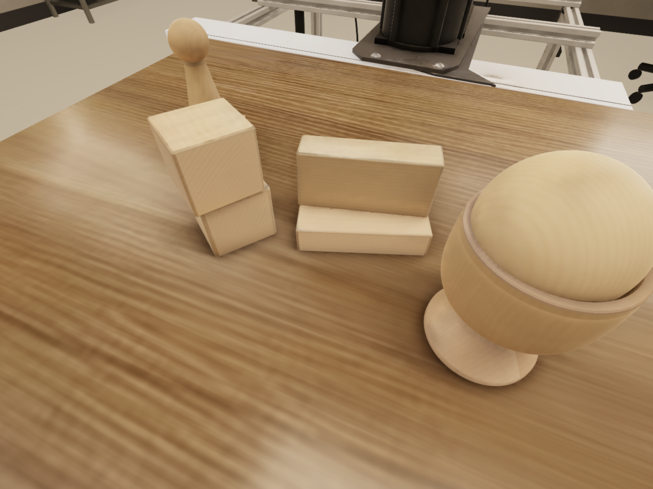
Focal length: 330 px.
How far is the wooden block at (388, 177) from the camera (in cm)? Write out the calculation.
Real span ≈ 6.0 cm
Edge pixels: (296, 170), (439, 181)
Span in the image = sqrt((439 - 296)^2 + (181 - 170)^2) = 143 px
Distance from the camera = focal length * real span / span in the image = 330 * 6.0 / 143 = 13.8 cm
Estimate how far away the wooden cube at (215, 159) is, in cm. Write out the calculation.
Real span ≈ 4.0 cm
Edge pixels: (193, 105), (233, 202)
Span in the image = sqrt((233 - 193)^2 + (202 - 105)^2) = 105 px
Distance from the camera = focal length * real span / span in the image = 330 * 4.0 / 105 = 12.6 cm
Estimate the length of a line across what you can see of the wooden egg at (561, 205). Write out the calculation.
Real span ≈ 3.5 cm
Edge pixels: (561, 150), (561, 297)
Span in the image = 297 - 150 = 147 px
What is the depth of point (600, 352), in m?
0.13
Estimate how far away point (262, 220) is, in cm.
15.6
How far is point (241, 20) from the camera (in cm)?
50.4
